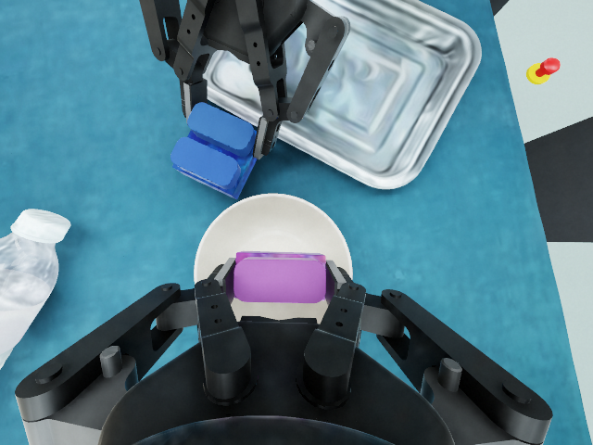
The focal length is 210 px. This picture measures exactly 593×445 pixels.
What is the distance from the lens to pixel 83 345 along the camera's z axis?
60mm

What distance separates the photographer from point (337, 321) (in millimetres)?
75

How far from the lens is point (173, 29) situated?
0.148 m

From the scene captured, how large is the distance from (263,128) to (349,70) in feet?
0.439

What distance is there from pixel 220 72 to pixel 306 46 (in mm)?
136

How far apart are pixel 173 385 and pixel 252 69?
162 mm

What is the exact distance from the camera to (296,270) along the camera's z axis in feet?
0.412

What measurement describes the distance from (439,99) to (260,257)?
9.21 inches

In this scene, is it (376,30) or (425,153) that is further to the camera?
(376,30)

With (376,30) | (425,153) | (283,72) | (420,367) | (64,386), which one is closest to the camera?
(64,386)

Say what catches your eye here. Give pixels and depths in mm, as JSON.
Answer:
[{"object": "purple toy block", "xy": [283, 285], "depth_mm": 124}]

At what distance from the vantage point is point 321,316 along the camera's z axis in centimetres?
16.6

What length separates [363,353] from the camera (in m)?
0.070

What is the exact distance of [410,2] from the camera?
0.218 metres

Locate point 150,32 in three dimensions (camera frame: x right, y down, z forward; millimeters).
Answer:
(-104, -133, 136)

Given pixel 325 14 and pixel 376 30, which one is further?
pixel 376 30

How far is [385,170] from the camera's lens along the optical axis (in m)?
0.220

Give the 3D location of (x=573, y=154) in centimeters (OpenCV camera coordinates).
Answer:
(32.4, -8.0, 28.1)
